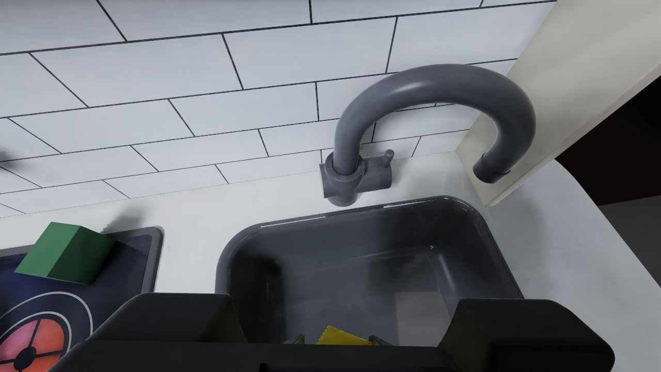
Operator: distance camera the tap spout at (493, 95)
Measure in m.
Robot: 0.124 meters
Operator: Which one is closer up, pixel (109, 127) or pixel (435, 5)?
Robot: pixel (435, 5)
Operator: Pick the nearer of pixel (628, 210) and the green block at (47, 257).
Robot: the green block at (47, 257)
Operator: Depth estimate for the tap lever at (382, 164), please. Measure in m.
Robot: 0.212 meters
